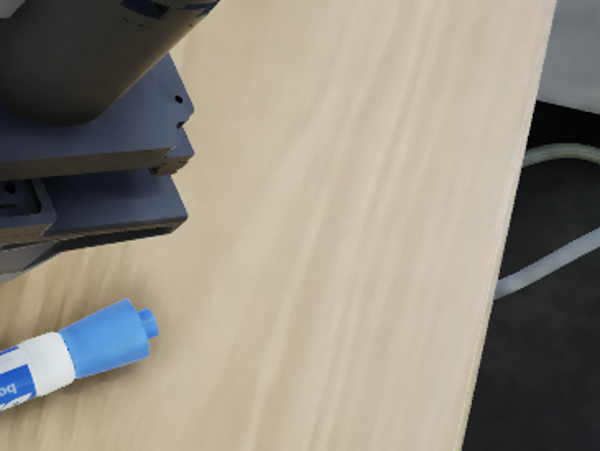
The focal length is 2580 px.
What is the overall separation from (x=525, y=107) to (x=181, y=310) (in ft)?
0.43

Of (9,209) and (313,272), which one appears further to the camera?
(313,272)

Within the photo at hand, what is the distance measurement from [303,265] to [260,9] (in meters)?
0.09

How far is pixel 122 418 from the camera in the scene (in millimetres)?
769

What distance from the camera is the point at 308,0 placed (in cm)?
82.6

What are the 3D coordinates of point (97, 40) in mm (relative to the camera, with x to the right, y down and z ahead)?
(-48, -44, 618)

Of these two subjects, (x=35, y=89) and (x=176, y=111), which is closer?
(x=35, y=89)

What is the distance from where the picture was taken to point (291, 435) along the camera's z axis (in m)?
0.77

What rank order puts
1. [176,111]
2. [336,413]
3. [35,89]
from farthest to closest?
[336,413] > [176,111] > [35,89]

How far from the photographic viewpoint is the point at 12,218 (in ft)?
2.12

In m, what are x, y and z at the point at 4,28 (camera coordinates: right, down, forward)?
(-0.072, -0.048, 0.623)

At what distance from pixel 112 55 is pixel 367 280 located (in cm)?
19.2

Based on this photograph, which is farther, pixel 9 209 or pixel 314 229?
pixel 314 229

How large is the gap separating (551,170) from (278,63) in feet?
2.86

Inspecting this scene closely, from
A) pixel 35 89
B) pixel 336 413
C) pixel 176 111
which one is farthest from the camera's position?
pixel 336 413

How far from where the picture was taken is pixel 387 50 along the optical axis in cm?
82.3

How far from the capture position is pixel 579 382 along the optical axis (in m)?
1.62

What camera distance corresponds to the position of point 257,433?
77.2 centimetres

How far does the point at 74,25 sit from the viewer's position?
0.61 m

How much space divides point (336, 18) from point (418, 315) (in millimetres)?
102

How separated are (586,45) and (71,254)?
834 millimetres

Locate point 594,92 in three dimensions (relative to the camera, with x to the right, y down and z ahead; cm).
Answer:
(18.5, -8.3, 163.1)

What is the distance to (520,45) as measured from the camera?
830 millimetres
